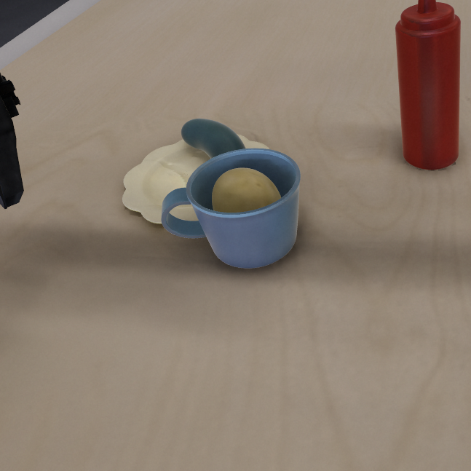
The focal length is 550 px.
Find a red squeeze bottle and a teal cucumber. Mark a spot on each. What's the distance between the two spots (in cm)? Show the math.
Red squeeze bottle: at (436, 78), depth ~ 29.5 cm
Teal cucumber: at (207, 129), depth ~ 34.3 cm
Gap across the image ~ 13.3 cm
Depth gap = 34.3 - 29.5 = 4.8 cm
Distance = sqrt(gap across the image**2 + depth gap**2) = sqrt(13.3**2 + 4.8**2) = 14.1 cm
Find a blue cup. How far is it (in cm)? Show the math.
Location: (267, 233)
Edge pixels: (162, 202), (298, 211)
Size in the image = sqrt((298 - 162)**2 + (211 - 202)**2) = 136 px
Real size ~ 6.8 cm
Depth = focal length * real size / size in the image = 550 * 6.8 / 136 = 27.5 cm
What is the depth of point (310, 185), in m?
0.333
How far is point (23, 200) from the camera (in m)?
0.352
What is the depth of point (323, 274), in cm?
27.2
